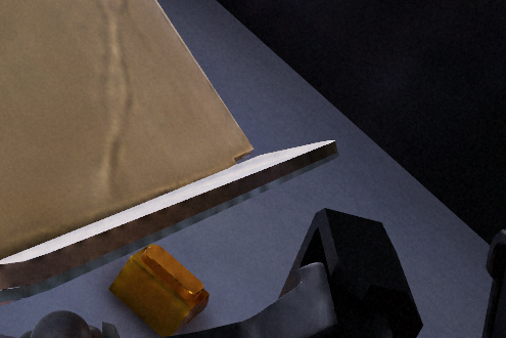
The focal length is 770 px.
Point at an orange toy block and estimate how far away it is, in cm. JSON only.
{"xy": [150, 269], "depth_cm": 30.0}
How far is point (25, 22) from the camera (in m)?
0.11
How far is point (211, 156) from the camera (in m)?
0.13
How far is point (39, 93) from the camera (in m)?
0.10
